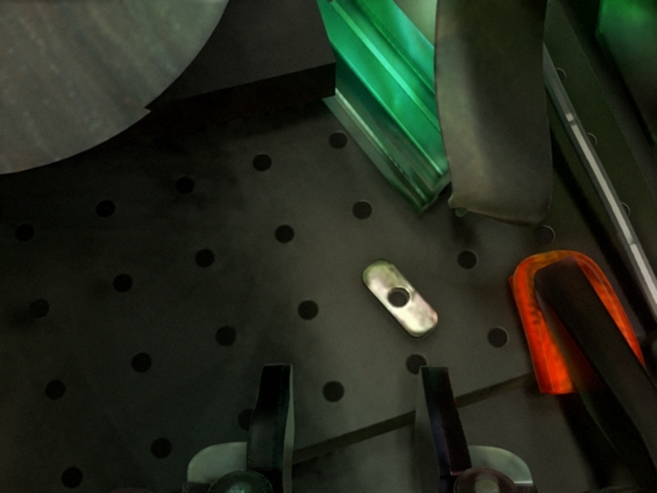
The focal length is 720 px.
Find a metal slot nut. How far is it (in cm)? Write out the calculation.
Pixel: (419, 321)
Edges: (368, 265), (429, 333)
Size in pixels = √((429 - 368)² + (333 - 265)²) = 91 px
Physical size ≈ 2.7 cm
Distance = focal length · physical size / size in pixels = 720 · 2.7 / 91 = 21.4 cm
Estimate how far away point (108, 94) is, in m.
0.182
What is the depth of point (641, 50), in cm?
25.5
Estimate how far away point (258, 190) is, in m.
0.230
